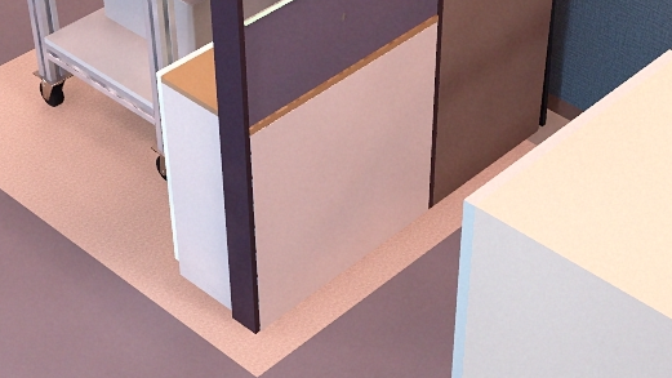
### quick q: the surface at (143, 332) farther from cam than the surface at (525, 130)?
no

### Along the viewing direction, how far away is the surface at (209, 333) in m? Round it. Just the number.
2.5

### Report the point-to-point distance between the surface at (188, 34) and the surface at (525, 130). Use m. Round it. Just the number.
0.7

